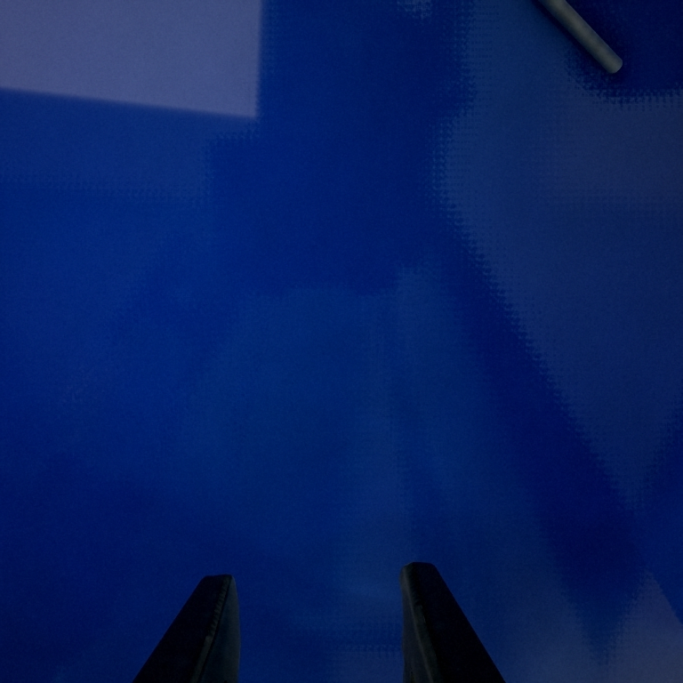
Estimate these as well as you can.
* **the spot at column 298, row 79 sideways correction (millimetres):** left 3
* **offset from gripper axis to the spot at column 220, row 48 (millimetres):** left 18, up 76
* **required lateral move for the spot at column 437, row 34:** right
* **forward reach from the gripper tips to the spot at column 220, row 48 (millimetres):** 67
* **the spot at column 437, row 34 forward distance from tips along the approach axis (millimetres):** 67
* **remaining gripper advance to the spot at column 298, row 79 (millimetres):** 67
